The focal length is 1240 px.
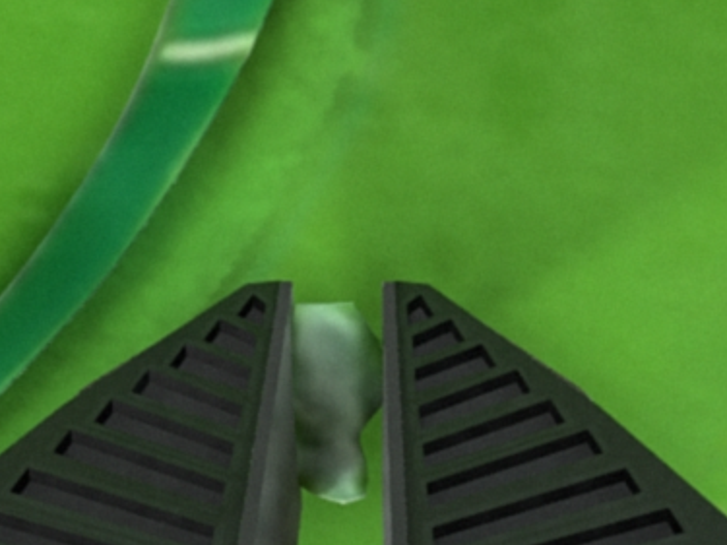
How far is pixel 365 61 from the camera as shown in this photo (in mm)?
137

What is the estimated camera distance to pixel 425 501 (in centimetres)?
8.8

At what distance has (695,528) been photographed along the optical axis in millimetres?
86

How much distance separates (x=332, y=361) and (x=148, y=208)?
0.029 meters

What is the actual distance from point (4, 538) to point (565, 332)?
73mm

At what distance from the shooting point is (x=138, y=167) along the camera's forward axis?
0.431 ft

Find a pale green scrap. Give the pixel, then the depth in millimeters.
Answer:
(351, 398), 117 millimeters

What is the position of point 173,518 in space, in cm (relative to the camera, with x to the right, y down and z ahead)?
(-1.4, 1.8, 8.8)

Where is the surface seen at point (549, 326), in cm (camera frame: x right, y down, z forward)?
(2.1, 0.6, 14.1)

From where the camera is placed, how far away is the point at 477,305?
0.140 m

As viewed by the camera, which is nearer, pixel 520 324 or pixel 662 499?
pixel 662 499

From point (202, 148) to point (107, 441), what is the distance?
0.051m

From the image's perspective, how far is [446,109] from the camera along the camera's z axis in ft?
0.451

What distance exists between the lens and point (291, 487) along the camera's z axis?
116mm

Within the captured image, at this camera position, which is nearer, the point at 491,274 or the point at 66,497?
the point at 66,497

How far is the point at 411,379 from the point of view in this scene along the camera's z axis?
10.1 cm
